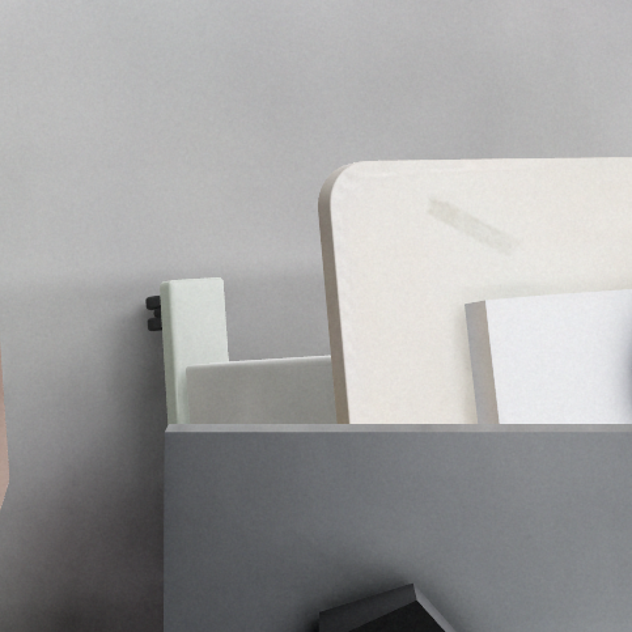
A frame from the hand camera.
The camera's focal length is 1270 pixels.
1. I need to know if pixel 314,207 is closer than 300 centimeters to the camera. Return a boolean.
true
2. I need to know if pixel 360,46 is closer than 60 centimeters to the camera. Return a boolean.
false
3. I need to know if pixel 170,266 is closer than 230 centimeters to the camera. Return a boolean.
true
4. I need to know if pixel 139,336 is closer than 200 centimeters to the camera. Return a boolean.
true
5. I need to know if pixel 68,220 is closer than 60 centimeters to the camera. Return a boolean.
false
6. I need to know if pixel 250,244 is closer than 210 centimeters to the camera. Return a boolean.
true
